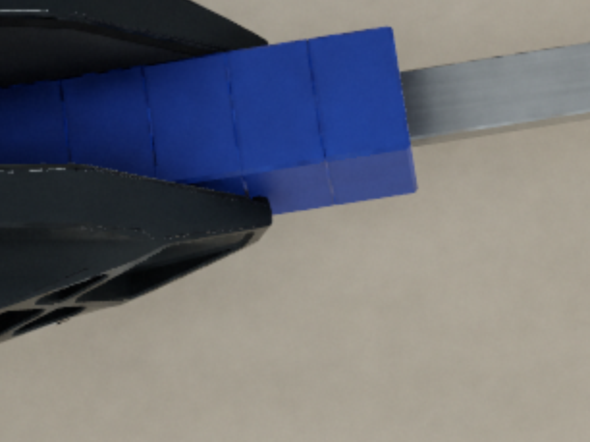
point [141, 161] distance from viewpoint (centimeters)	47.0
camera-to-fork at pixel [249, 120] distance (centimeters)	47.1
point [515, 172] distance from lens (centimeters)	54.0
distance point [425, 244] to the fork at pixel [249, 120] (centimeters)	7.3
